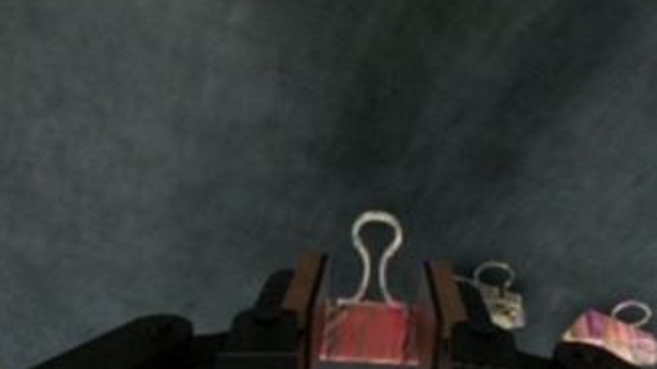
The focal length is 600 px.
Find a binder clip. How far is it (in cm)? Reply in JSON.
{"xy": [380, 343], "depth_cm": 15.4}
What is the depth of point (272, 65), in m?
0.150
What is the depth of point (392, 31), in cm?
14.5
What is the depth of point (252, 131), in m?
0.161
